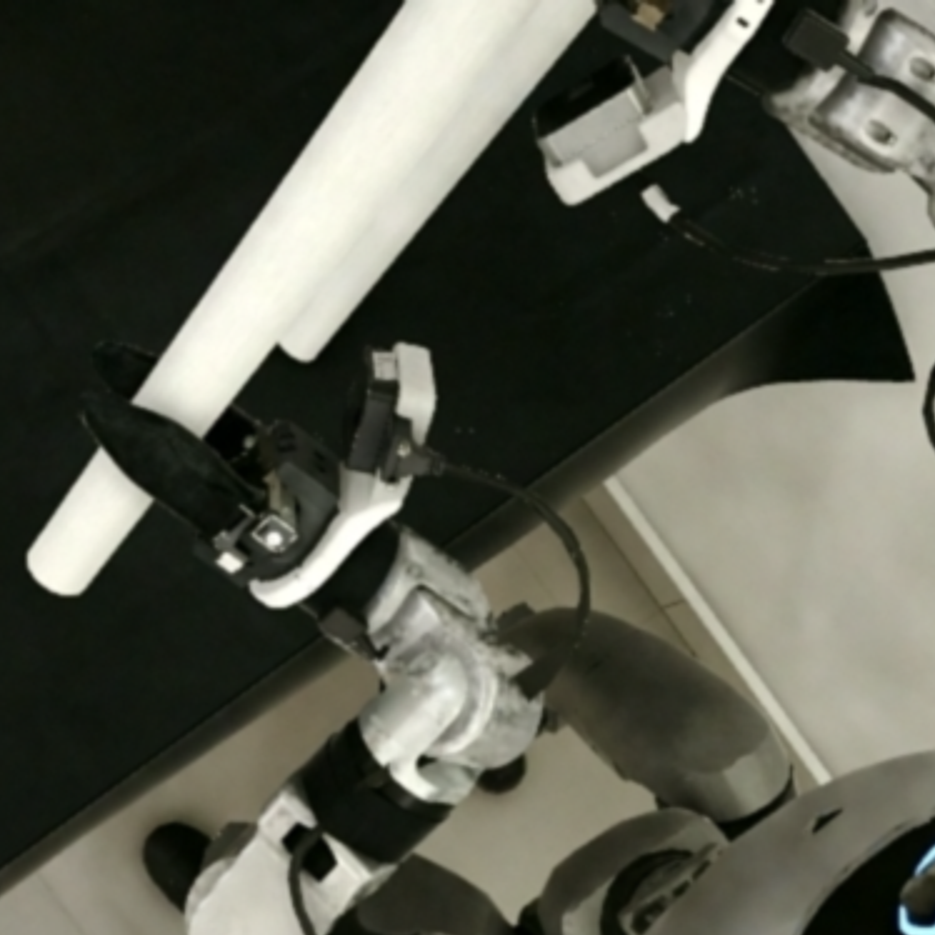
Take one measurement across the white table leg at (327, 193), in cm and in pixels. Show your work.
Actual size ≈ 3.5 cm
Edges: (292, 166), (367, 224)
Apparent size = √((367 − 292)² + (224 − 166)²) = 95 px
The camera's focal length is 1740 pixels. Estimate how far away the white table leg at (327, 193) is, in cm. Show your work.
Depth = focal length × actual size / apparent size = 1740 × 3.5 / 95 = 64.1 cm
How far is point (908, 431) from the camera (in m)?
1.30
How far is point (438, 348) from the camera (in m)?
1.11
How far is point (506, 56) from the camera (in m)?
0.96
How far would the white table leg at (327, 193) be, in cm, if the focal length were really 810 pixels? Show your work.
Depth = focal length × actual size / apparent size = 810 × 3.5 / 95 = 29.8 cm
